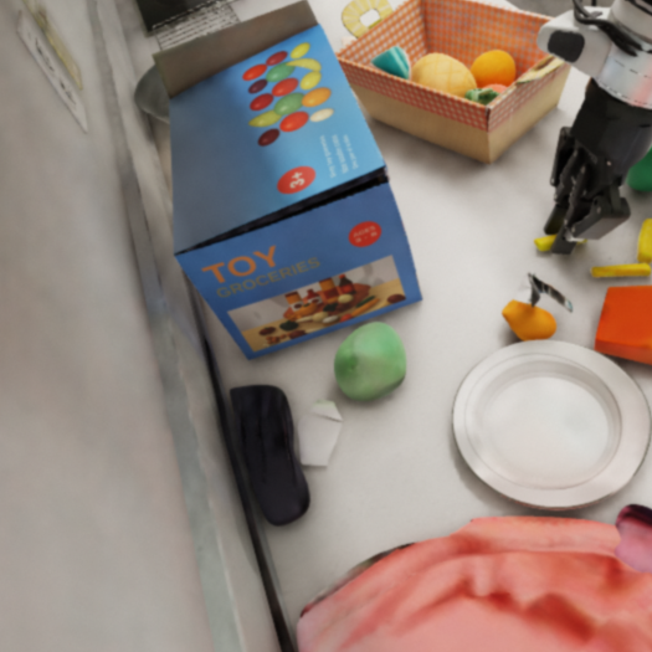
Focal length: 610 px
- From where this photo was taken, how far away is the plate located at column 568, row 431, in cm?
= 51.7
- From where this photo was taken, how far away is the orange toy located at column 529, row 323, in cm?
= 55.2
- From where this photo was taken, how far away is the green toy located at column 378, row 347, in cm?
= 54.5
- Tell me if the plate located at column 568, row 431 would slide into a 40 centimeters opening without touching the sides. Write 1 for yes and 0 for no.
= 1
